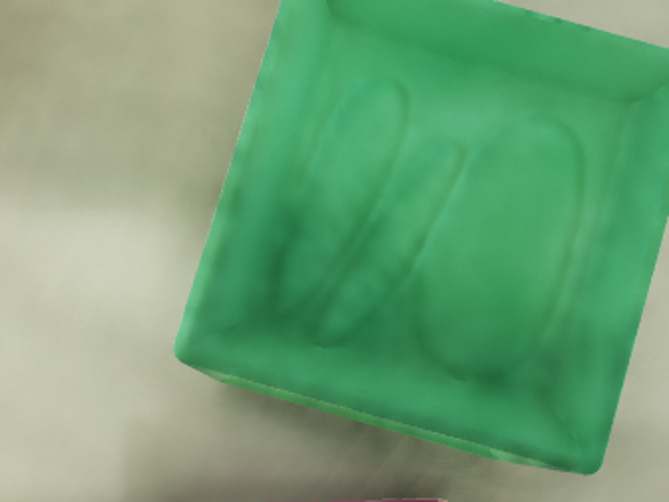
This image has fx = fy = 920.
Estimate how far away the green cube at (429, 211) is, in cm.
11.2
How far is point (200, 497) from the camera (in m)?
0.165
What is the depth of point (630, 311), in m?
0.112
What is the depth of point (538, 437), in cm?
11.1
